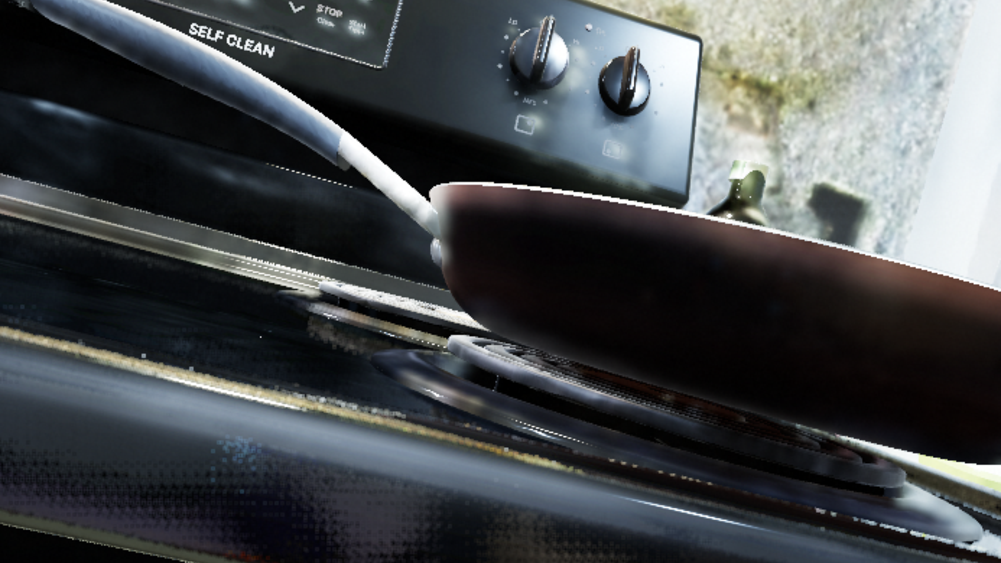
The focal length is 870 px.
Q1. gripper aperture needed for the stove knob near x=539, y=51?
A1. Just about 4.9 centimetres.

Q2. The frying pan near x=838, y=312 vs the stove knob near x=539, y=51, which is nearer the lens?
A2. It's the frying pan.

